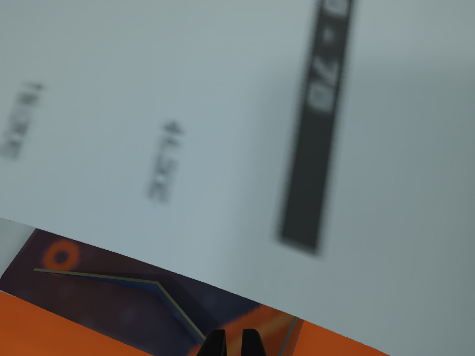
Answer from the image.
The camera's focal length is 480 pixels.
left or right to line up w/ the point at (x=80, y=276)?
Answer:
Left
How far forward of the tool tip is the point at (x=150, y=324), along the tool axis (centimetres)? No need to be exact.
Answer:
4 centimetres
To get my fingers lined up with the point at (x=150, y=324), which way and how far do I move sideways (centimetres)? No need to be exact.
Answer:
3 centimetres left
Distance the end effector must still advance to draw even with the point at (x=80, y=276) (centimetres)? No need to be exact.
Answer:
5 centimetres
